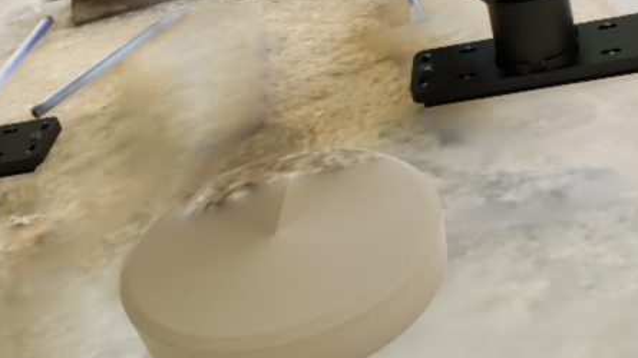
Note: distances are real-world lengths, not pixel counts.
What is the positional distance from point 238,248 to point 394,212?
0.10 metres

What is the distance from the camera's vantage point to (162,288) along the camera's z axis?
761 mm

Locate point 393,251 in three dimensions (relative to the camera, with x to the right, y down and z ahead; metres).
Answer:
(0.045, 0.044, 0.732)

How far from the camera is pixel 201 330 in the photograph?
0.71 m

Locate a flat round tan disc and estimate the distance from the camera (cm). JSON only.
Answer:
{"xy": [373, 226], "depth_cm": 75.9}

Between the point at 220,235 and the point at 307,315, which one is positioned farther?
the point at 220,235

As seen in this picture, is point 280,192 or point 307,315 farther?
point 280,192

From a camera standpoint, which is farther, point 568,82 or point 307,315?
point 568,82

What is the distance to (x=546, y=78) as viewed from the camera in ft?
3.00

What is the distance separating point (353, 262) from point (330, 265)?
0.01 metres

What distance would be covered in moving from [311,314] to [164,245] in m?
0.15

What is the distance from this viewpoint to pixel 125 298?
30.22 inches

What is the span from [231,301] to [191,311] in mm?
25

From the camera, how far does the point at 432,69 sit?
95.9 cm

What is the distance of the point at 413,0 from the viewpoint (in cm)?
108.9

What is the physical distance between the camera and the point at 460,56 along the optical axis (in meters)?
0.97

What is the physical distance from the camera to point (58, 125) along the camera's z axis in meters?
1.06

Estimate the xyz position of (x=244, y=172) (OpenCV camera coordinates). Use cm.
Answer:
(-5.3, -0.5, 85.6)
